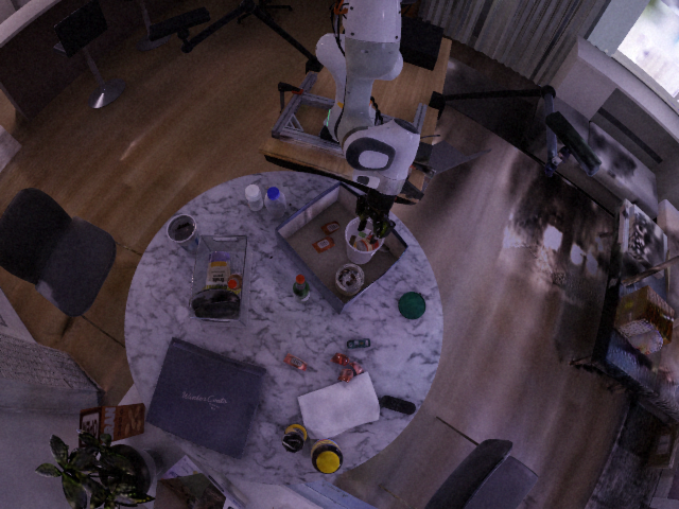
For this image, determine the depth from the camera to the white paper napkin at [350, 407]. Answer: around 92.6 cm
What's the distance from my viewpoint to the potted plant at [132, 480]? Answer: around 68.6 cm
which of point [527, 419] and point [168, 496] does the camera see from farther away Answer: point [527, 419]
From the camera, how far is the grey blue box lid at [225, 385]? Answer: around 90.0 cm
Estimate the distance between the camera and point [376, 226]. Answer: around 91.2 cm
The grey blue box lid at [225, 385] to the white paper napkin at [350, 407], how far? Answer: around 36.9 cm
